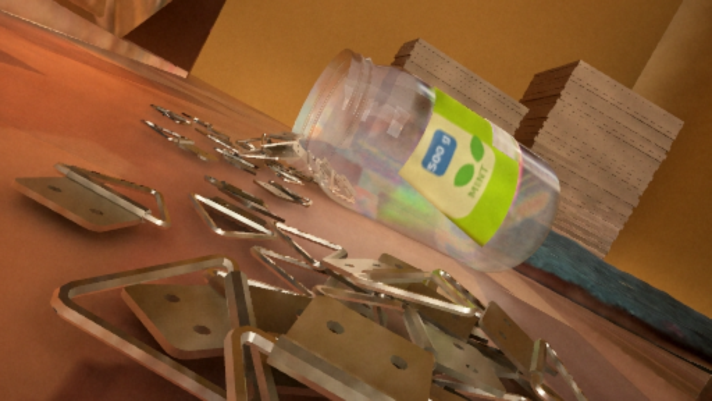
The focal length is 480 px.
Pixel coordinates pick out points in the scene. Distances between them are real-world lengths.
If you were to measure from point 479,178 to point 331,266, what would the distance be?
0.541 feet

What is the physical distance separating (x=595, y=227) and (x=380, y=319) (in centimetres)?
126.1

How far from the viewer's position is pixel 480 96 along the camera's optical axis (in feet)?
3.591

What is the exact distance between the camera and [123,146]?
0.438 ft

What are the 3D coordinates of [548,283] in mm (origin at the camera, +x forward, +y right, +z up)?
(472, 190, -82)

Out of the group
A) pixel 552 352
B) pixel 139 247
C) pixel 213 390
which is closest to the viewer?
pixel 213 390

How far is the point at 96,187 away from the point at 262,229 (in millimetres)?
39

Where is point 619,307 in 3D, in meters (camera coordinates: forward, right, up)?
(0.474, 0.261, -0.105)

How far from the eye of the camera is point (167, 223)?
3.14 inches

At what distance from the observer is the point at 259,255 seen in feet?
0.300

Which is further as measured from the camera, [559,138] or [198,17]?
[559,138]

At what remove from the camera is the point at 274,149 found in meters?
0.252

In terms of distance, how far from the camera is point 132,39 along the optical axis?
88.4 centimetres

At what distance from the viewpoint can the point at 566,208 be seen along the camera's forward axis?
1.182 m

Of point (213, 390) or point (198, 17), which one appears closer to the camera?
point (213, 390)

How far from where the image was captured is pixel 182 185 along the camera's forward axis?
0.126 metres

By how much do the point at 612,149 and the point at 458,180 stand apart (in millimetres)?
1104

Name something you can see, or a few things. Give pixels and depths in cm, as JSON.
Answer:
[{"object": "triangular metal fastener", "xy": [71, 198], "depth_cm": 7.1}]
